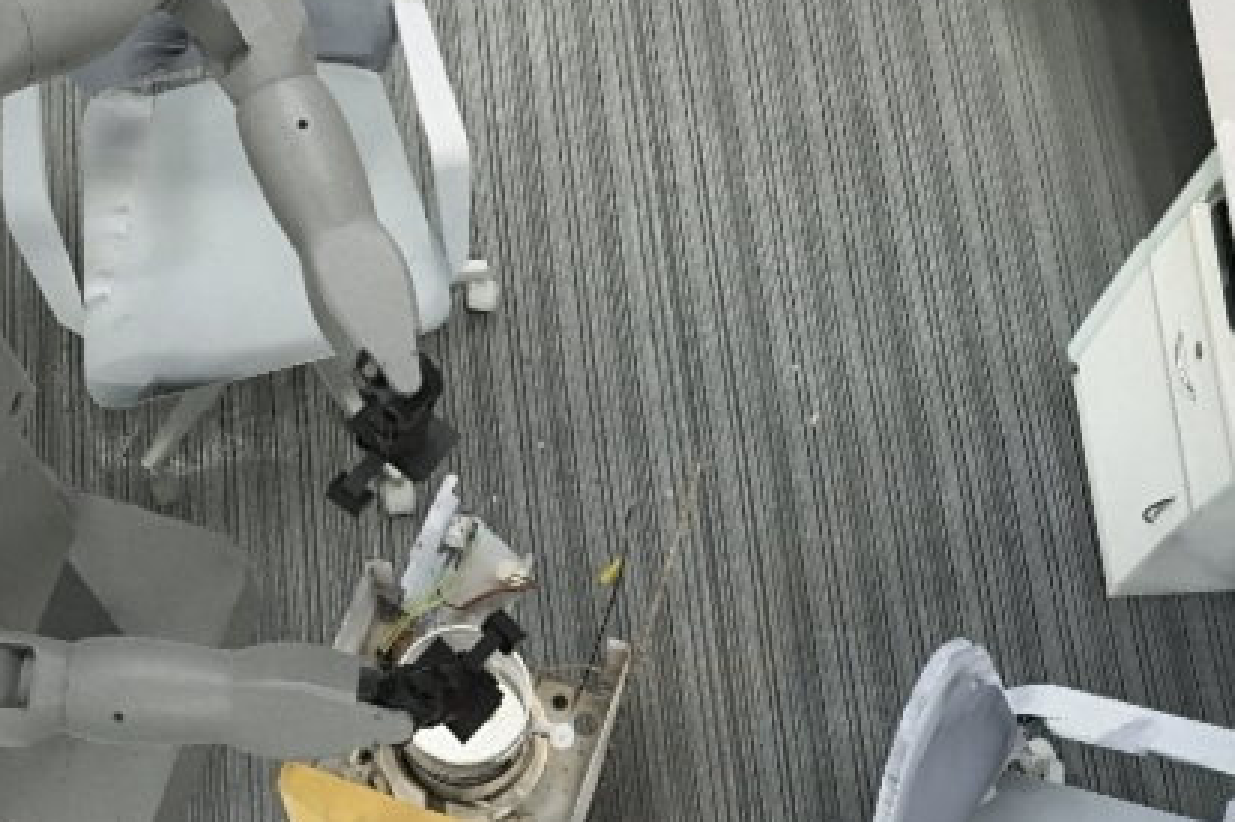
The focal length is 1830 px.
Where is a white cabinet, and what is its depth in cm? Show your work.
Position in the image: (1137, 431)
Edges: (1112, 281), (1157, 552)
Apparent size = √((1157 − 1112)² + (552 − 281)²) = 275 px
Real size ≈ 44.0 cm
Distance = focal length × real size / apparent size = 1830 × 44.0 / 275 = 292.8 cm
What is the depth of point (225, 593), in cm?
268.0
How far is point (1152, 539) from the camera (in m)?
2.73
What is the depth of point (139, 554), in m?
2.69
